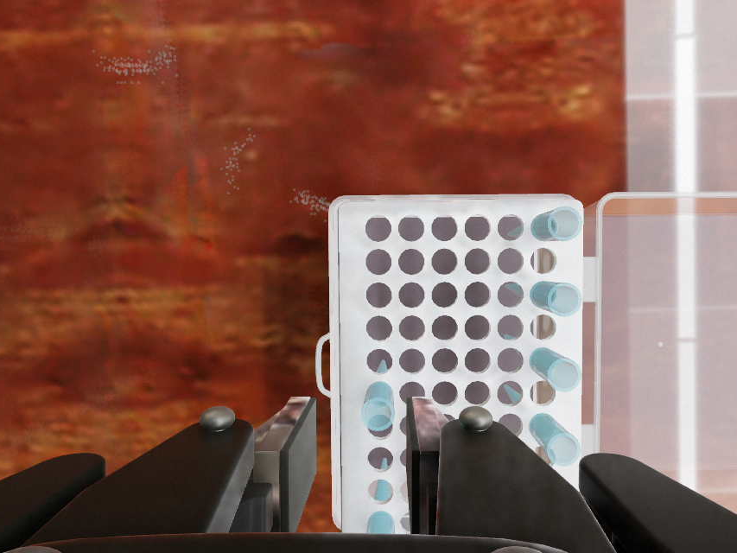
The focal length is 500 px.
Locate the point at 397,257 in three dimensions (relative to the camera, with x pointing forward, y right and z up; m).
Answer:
(0.158, 0.009, 0.006)

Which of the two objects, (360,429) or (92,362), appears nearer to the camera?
(360,429)

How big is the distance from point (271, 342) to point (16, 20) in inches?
6.80

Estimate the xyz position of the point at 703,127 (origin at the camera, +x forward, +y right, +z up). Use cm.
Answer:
(20.7, 14.3, 6.3)

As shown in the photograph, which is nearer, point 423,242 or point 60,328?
point 423,242

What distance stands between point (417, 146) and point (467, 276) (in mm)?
79

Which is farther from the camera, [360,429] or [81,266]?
[81,266]

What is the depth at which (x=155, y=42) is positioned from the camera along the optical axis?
0.216m

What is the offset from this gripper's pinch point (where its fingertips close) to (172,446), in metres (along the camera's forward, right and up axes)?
(-0.049, -0.029, 0.014)

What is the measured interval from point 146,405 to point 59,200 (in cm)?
9.6

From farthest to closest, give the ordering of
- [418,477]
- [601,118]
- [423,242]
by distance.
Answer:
[601,118]
[423,242]
[418,477]

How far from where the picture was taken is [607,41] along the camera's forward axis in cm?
20.8

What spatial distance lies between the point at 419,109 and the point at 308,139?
4.9cm

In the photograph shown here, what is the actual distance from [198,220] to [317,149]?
60 mm

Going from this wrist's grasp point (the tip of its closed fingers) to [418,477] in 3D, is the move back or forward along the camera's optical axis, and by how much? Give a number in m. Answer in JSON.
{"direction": "back", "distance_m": 0.035}

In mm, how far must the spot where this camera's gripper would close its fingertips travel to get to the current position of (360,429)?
34

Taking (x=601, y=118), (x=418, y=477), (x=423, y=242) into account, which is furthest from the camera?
(x=601, y=118)

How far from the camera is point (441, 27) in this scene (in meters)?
0.211

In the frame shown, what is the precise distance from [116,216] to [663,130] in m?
0.236

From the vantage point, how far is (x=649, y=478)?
0.070m

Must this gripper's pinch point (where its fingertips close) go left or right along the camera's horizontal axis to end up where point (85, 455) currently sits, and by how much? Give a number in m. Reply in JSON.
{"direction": "left", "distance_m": 0.043}

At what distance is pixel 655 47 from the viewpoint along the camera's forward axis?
20.7 cm

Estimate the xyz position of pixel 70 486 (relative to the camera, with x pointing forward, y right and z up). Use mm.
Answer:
(72, -41, -29)

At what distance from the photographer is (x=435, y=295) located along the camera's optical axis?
213 millimetres

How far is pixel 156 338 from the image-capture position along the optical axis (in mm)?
222

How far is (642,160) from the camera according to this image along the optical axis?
0.686 ft

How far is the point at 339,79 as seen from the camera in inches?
8.41
